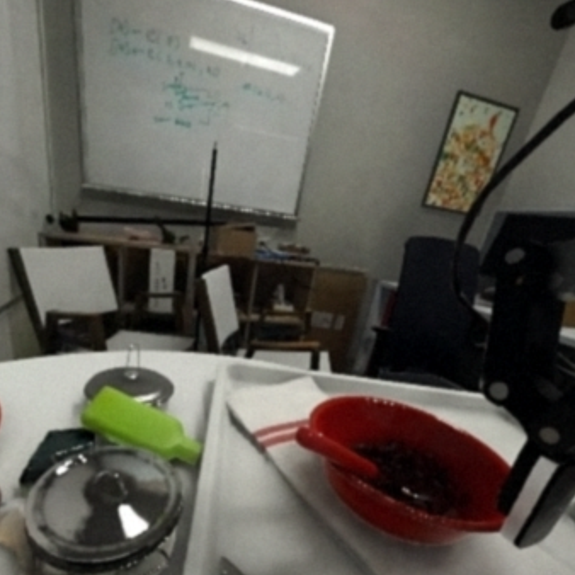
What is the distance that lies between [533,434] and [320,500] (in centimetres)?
19.7

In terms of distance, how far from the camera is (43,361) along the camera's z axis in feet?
1.287

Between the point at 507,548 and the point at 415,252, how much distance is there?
4.663 ft

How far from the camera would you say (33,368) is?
14.50 inches

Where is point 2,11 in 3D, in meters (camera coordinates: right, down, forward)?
(-0.978, -0.873, 1.151)

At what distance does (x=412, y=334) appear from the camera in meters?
1.592

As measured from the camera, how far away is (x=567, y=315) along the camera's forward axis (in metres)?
1.614

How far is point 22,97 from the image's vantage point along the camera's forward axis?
1.285 metres

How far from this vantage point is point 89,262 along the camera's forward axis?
1.386 m

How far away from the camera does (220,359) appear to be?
53.0cm

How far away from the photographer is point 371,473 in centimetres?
22.7

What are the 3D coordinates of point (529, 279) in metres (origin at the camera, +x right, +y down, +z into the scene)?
(0.078, 0.004, 0.128)

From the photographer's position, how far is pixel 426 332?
1616 millimetres

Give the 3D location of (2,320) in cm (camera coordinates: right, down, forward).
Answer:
(-105.0, 13.9, 99.4)
